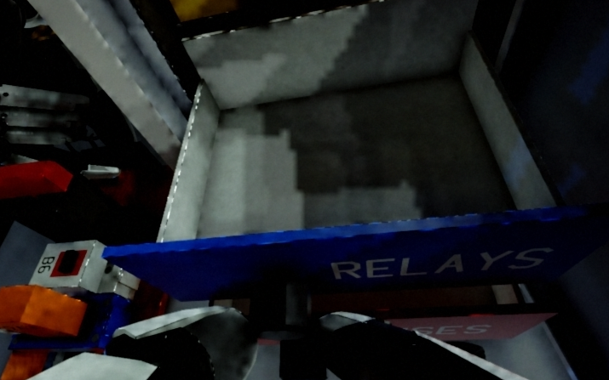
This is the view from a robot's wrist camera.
* **the relay seen at (6, 308) z-depth:** 18.9 cm
* **farther from camera (the spot at (243, 260) vs the spot at (127, 125)):** the spot at (127, 125)
* **farther target (the spot at (264, 276), the spot at (508, 326)):** the spot at (508, 326)
* **farther from camera (the spot at (434, 226) vs the spot at (45, 136)):** the spot at (45, 136)
* **the spot at (587, 240) distance to camera:** 10.2 cm
* **real distance the spot at (508, 326) to the relay seen at (6, 308):** 27.3 cm
